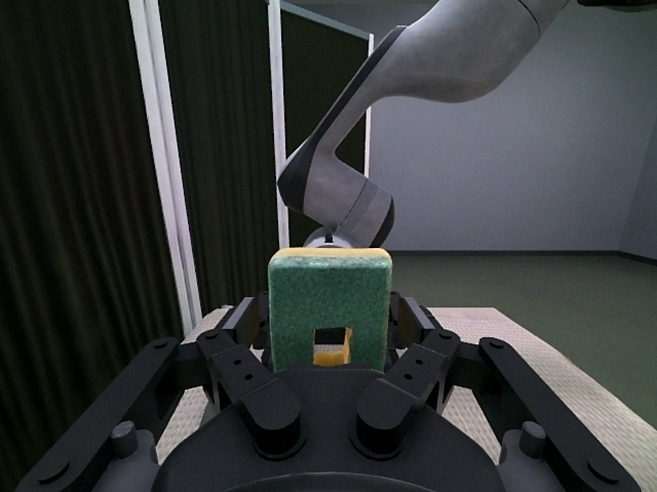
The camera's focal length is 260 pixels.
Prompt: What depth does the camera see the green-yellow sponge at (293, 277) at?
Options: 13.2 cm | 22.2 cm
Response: 13.2 cm

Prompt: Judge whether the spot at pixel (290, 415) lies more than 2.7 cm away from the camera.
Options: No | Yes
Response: Yes

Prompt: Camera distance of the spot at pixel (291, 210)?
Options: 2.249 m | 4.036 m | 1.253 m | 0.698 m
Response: 1.253 m

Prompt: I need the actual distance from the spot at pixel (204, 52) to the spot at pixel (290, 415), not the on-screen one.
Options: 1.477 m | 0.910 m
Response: 0.910 m

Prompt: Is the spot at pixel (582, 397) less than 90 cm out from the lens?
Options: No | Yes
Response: Yes

